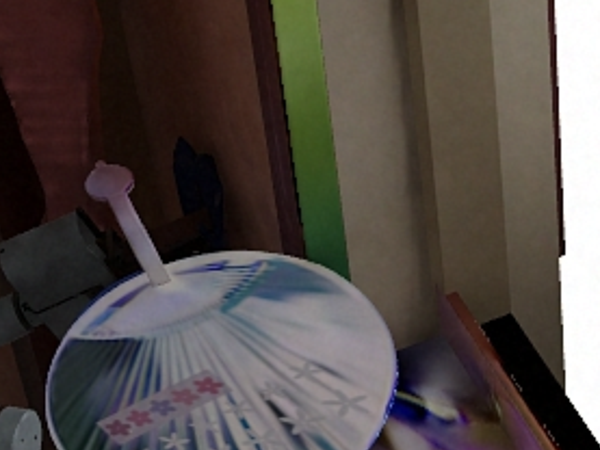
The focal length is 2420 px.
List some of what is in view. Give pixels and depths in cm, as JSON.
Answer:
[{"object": "hand fan", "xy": [302, 381], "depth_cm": 188.0}, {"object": "dark blue cloth", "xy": [200, 171], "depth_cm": 229.4}]

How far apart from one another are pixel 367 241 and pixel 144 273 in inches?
7.31

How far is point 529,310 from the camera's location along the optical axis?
2128 mm

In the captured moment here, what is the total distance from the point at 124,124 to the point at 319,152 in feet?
2.49

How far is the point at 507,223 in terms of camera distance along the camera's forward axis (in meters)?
2.05

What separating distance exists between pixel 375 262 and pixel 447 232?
0.07 metres

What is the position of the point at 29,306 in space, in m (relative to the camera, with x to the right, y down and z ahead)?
(-0.256, 0.077, 2.286)

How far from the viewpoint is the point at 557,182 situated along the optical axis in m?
2.04

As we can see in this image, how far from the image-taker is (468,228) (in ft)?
6.52

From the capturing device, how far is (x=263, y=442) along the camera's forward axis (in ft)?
6.04

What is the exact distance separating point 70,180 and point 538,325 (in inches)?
19.38

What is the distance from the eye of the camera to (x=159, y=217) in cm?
273.5

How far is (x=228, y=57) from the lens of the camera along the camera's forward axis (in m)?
2.06

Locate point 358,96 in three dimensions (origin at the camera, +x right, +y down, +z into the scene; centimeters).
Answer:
(4.6, -10.1, 188.8)

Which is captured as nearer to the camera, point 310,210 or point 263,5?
point 263,5

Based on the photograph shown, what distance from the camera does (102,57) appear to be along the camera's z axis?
255.7 centimetres
